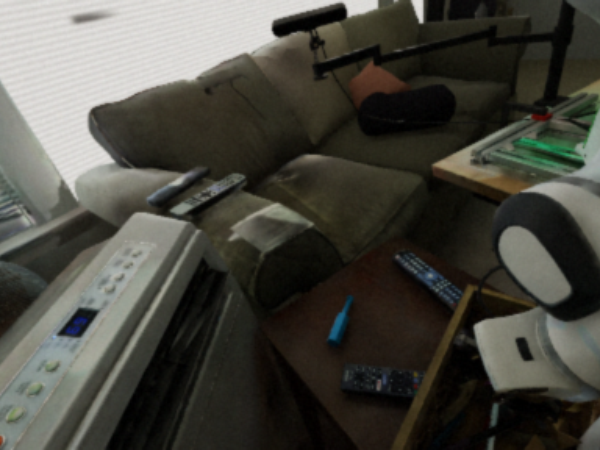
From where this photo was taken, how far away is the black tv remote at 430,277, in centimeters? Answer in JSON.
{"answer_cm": 68.5}
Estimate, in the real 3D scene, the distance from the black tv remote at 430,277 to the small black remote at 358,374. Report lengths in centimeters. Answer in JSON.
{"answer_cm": 24.3}
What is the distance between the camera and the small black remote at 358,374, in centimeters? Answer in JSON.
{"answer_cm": 56.0}
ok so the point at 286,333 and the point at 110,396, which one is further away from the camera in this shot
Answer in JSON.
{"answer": "point at 286,333"}
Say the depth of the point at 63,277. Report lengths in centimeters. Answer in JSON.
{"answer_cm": 58.1}
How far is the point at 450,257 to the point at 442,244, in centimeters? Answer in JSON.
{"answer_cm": 9.0}
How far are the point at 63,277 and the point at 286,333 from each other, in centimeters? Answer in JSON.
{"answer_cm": 38.4}
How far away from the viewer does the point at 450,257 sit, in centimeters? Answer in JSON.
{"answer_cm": 155.7}
